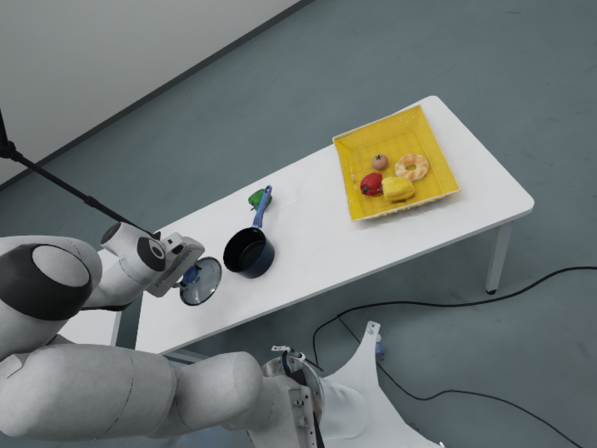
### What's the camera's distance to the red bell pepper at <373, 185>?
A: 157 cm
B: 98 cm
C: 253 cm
B

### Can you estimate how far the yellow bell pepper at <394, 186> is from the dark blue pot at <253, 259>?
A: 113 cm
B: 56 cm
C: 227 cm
B

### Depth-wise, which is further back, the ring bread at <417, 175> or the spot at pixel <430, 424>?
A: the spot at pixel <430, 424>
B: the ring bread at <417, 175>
A

